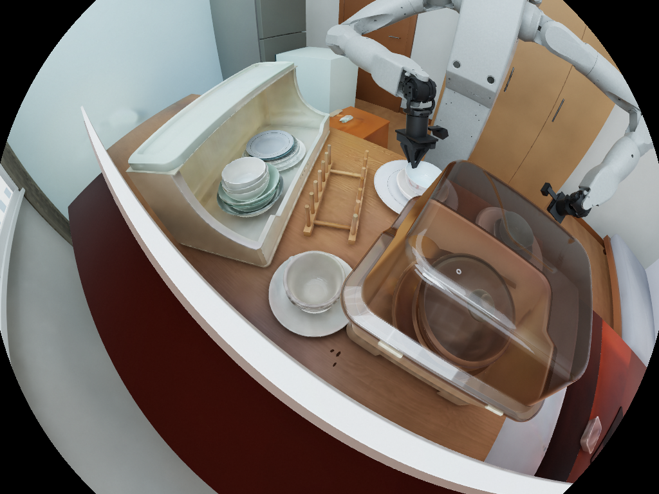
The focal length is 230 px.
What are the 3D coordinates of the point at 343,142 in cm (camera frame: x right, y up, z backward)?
(4.7, 35.9, -74.9)

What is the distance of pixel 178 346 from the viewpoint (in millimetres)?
457

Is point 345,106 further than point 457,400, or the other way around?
point 345,106

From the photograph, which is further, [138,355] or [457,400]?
[138,355]

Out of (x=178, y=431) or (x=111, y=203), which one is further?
(x=111, y=203)

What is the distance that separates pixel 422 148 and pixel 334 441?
0.71 m

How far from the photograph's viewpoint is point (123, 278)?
538 mm

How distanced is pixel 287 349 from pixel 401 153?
2.16 m

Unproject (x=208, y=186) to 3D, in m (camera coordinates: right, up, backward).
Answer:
(-0.341, 0.171, -0.584)

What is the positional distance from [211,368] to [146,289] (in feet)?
1.04

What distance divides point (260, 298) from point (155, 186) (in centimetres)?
29.9

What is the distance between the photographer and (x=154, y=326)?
47.5 centimetres

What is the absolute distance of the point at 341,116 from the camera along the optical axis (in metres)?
1.50

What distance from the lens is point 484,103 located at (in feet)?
1.87

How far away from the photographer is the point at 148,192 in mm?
347

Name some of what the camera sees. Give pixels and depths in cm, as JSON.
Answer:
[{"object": "white bowl", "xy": [248, 173], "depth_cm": 54.4}, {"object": "wooden plate rack", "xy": [323, 183], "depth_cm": 60.6}]

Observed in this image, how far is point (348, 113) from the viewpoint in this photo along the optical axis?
1527 millimetres

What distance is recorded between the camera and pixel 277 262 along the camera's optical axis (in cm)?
49.9
